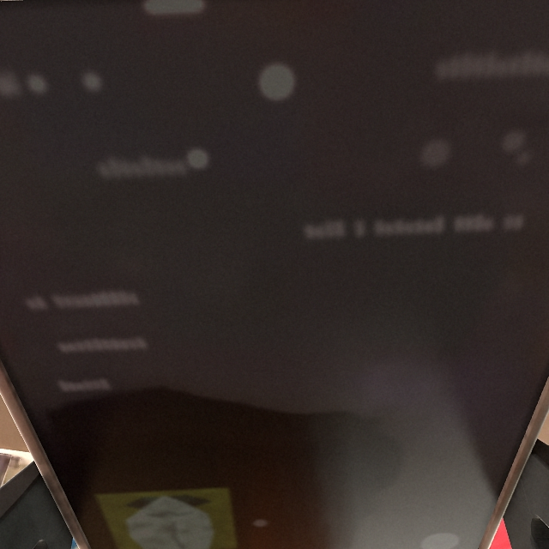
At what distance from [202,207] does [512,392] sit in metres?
0.053

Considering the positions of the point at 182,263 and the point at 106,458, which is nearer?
the point at 182,263

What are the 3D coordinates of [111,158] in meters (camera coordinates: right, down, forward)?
(-0.016, -0.012, 0.057)

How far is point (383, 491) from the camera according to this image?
98 millimetres

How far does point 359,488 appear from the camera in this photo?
9.7 cm

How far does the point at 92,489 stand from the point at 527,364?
0.071 meters

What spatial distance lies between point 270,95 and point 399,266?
2.6 cm

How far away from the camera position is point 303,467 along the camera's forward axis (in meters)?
0.092

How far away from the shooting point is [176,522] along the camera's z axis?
101 mm

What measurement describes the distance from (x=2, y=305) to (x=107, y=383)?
0.018m

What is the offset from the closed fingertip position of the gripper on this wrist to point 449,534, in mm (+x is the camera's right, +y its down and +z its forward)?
(31, 15, 3)

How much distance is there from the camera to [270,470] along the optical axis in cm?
9.2

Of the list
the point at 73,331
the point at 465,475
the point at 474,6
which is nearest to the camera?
the point at 474,6

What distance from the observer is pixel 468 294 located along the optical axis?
0.070 m

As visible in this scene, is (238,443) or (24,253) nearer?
(24,253)

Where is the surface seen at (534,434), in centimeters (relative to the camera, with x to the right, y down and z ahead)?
(4.0, 2.5, 8.8)

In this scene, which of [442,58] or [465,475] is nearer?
[442,58]

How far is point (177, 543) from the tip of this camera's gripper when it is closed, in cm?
2.5

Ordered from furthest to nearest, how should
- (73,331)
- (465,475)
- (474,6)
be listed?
(465,475), (73,331), (474,6)

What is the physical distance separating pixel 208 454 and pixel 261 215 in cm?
4.5

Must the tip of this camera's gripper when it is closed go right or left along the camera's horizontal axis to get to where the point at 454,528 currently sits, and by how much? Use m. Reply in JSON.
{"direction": "right", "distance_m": 0.032}

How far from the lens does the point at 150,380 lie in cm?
7.7

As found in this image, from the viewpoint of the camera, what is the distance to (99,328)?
7.1 centimetres

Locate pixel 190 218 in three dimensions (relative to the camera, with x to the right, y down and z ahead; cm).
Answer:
(-0.9, -0.6, 6.1)

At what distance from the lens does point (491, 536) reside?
0.108 metres

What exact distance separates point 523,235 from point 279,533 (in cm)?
7.2
